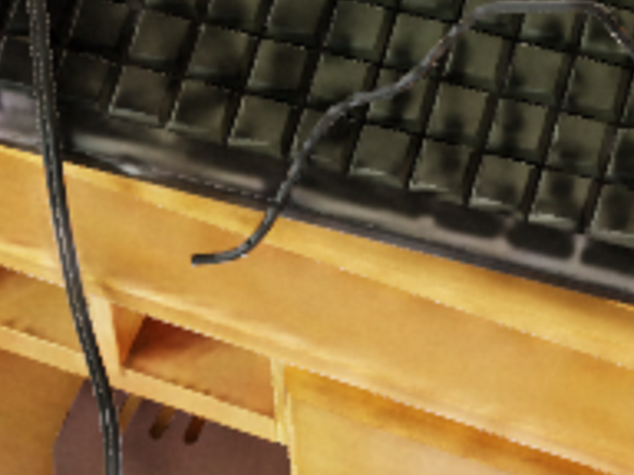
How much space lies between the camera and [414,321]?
1614 millimetres

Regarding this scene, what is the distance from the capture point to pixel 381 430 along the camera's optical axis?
1758mm

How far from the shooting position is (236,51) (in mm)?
1579

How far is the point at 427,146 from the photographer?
1563mm

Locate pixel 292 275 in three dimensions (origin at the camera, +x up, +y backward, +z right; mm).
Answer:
(-12, -1622, -8)

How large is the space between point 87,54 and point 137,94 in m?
0.023

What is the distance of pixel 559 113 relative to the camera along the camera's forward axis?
1.572 m

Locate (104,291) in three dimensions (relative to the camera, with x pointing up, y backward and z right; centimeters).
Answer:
(-1.7, -164.0, -6.6)

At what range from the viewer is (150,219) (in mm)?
1631

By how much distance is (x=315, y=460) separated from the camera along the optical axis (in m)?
1.801

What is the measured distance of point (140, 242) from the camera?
5.352ft

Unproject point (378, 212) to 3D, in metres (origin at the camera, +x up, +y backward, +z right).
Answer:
(0.007, -1.563, 0.018)

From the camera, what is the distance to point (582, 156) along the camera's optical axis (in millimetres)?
1559
